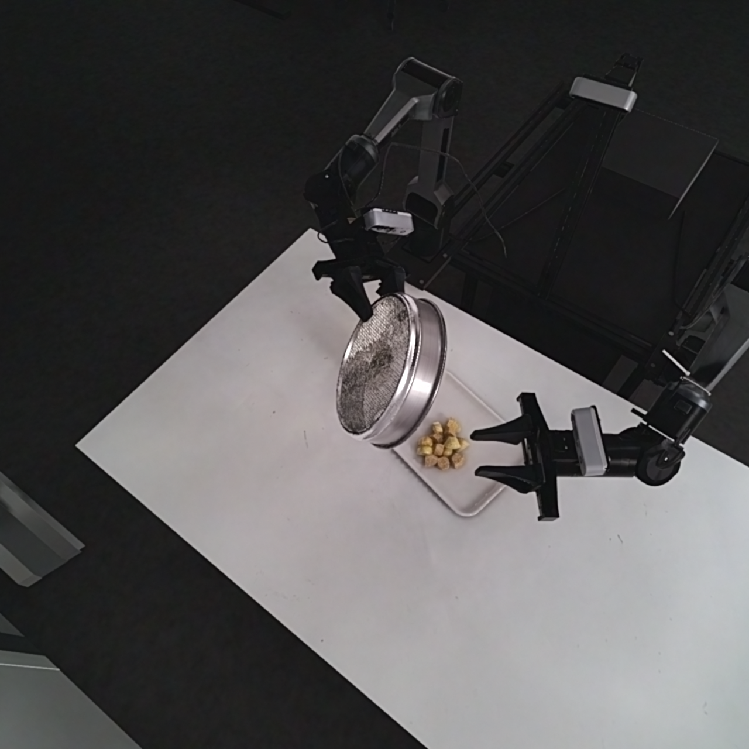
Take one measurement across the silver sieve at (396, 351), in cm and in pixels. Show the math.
Actual size ≈ 18.7 cm
Endpoints: (367, 441), (415, 297)
Size in the image = √((415 - 367)² + (441 - 297)²) = 152 px
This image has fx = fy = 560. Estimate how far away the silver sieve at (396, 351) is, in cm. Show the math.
Depth = focal length · actual size / size in the image = 560 · 18.7 / 152 = 68.9 cm
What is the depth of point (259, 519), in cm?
97.0
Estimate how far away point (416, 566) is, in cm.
92.5
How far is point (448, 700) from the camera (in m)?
0.826
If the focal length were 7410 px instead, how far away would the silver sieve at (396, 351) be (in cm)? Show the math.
Depth = focal length · actual size / size in the image = 7410 · 18.7 / 152 = 911.6 cm
